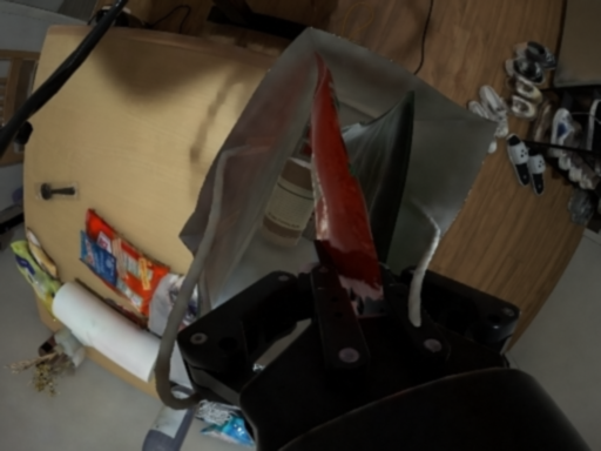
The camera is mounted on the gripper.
Camera-to-white paper towel roll near (92, 315) range in meters? Answer in JSON. Answer: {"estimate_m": 0.461}
What's the depth to the red packet near (132, 287) in meters? Answer in JSON. Answer: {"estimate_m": 0.463}
Find the depth of the black shoe near (540, 59). Measure in meters. Answer in JSON. Answer: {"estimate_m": 0.783}
